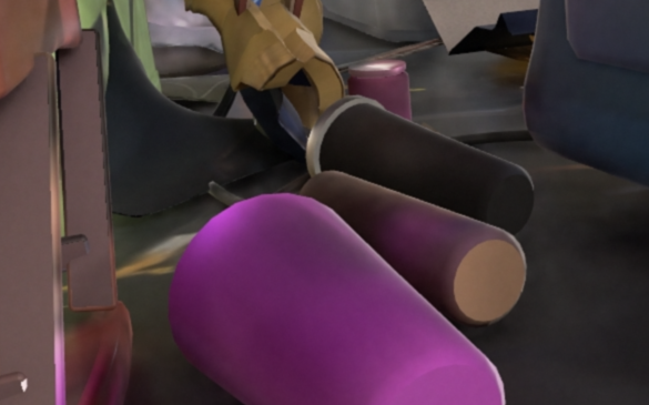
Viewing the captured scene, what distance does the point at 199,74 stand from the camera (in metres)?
0.851

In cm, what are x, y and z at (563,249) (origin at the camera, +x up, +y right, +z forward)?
(-1.7, 8.9, 37.2)

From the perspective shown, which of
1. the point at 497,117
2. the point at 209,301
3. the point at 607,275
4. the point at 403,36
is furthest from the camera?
the point at 403,36

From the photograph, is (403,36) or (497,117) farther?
(403,36)

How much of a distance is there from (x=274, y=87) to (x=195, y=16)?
0.368m

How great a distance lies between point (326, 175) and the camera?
37.9 cm

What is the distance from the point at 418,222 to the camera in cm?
31.0

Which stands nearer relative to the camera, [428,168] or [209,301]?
[209,301]

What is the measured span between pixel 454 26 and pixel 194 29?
0.210m

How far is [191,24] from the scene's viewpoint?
0.801m

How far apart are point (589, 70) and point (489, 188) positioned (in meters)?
0.057

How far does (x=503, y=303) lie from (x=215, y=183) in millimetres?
220

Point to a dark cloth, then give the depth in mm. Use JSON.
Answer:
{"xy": [148, 125], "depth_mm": 521}

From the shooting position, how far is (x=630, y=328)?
300 millimetres

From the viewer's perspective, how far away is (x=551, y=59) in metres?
0.393

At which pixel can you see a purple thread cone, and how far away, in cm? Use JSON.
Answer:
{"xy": [288, 313], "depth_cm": 22.8}

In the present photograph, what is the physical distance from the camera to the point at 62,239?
30.0cm

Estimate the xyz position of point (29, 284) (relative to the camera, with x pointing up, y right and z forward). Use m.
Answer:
(-0.017, -0.063, 0.214)

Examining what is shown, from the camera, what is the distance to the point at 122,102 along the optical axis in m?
0.524
